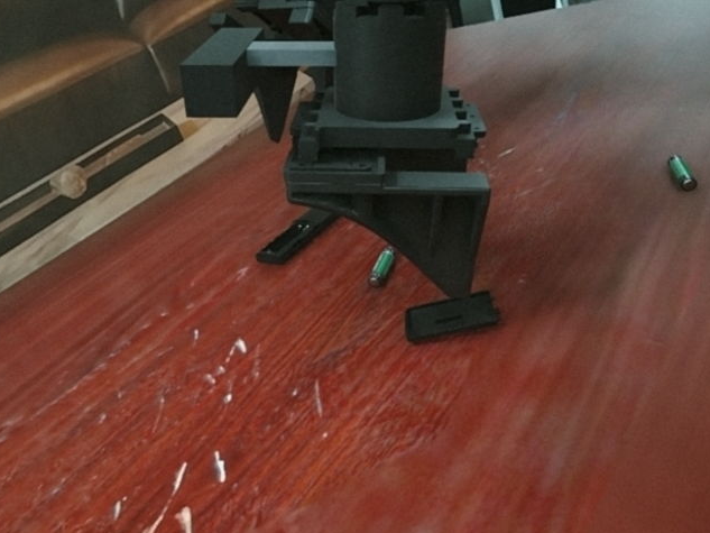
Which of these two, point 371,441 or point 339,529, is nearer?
point 339,529

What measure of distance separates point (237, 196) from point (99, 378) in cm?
31.9

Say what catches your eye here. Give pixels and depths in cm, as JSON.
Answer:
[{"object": "black remote control", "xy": [320, 218], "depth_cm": 58.8}, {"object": "black battery cover", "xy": [475, 309], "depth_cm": 41.4}]

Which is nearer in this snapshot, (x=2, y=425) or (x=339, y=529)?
(x=339, y=529)

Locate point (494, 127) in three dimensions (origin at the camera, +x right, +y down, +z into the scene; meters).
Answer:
(0.147, -0.147, 0.686)

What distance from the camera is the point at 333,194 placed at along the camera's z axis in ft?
1.094

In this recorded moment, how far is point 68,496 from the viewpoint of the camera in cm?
37.6

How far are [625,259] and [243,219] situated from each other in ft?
1.300

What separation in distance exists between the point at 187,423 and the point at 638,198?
0.352m

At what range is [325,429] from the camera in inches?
14.19

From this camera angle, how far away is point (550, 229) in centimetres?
47.3

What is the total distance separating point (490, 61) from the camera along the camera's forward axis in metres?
0.914

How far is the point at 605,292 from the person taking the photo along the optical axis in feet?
1.285

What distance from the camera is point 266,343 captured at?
0.456 metres

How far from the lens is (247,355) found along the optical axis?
1.478ft

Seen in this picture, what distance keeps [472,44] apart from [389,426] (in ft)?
2.731

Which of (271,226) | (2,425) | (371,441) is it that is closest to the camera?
(371,441)

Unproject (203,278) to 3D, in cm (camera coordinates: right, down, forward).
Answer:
(-13.9, 1.1, 58.2)
